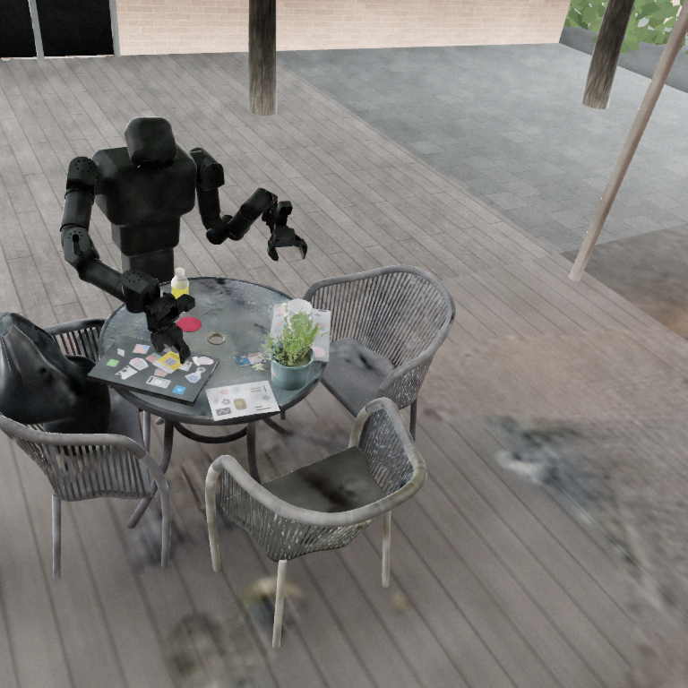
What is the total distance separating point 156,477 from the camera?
2078 millimetres

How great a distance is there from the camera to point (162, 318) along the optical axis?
2048 mm

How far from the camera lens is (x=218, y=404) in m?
2.069

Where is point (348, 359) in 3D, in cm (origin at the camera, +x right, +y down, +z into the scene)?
(1.7, 6.7, 281.1)

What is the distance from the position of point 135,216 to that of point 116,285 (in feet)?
1.507

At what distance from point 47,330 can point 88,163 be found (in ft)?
1.895

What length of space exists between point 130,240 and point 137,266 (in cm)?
12.7

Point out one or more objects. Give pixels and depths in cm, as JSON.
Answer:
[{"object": "green plant", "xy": [285, 371], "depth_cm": 210.5}, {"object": "white sticker sheet", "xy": [265, 400], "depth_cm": 211.2}, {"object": "black laptop", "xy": [117, 364], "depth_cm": 211.2}, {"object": "chair", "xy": [122, 474], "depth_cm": 205.7}]

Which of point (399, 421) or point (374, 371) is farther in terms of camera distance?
point (374, 371)

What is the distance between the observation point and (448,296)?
2.624m

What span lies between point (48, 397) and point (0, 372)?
0.157m

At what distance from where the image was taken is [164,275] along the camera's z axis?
2.624 metres

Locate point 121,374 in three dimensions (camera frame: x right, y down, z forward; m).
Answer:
(-0.698, 0.097, 2.075)

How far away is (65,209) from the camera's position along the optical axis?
213.4cm

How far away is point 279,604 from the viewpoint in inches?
82.70

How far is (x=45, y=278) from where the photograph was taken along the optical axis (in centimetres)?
373.8

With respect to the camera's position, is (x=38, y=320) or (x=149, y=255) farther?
(x=38, y=320)

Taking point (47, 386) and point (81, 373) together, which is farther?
point (81, 373)
